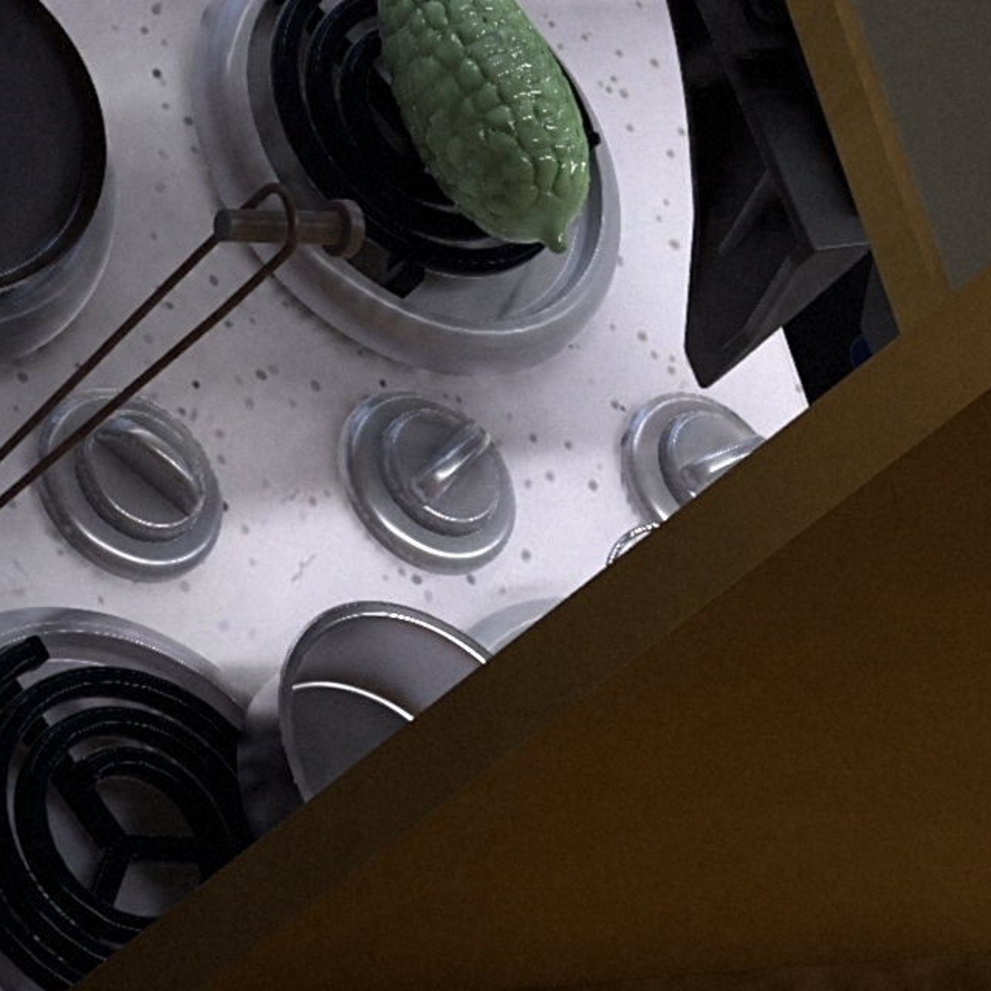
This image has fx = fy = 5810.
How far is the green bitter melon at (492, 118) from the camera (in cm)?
150.5
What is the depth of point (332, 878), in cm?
113.3
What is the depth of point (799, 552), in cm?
103.6
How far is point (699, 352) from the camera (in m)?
1.441
